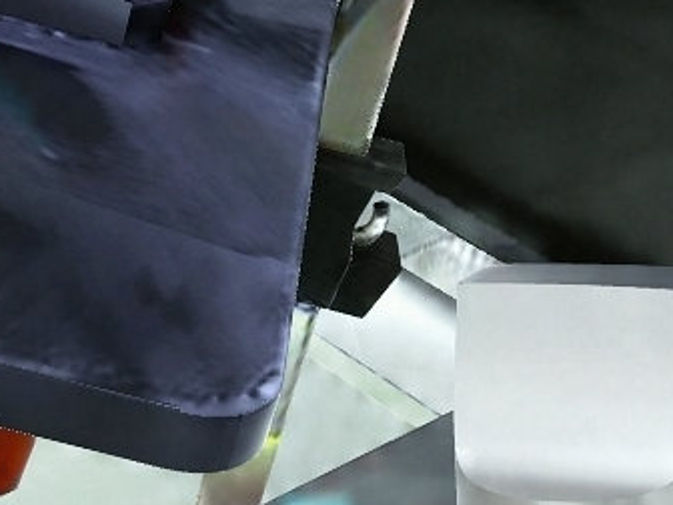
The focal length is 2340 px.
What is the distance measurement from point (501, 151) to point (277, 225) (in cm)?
75.8

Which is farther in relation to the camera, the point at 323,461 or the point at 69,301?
the point at 323,461

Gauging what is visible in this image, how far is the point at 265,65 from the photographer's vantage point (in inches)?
22.82

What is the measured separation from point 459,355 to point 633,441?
3.1 centimetres

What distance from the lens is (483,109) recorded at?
4.146 ft

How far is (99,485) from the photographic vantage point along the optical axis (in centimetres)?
136.7

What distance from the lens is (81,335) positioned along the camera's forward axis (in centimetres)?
45.8

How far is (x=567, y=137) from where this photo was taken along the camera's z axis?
123.8 cm

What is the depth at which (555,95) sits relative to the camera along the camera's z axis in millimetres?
1235

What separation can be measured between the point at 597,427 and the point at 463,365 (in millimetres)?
24

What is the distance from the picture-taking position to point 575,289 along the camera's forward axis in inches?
12.67

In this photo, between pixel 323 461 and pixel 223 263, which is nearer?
pixel 223 263

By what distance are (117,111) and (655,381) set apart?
24.9cm

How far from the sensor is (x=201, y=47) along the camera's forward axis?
57.9 centimetres

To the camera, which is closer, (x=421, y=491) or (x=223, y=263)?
(x=421, y=491)

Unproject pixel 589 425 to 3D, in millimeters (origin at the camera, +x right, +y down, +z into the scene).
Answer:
(34, 24, 319)

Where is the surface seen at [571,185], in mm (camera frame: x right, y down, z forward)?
(125, -36, 1244)
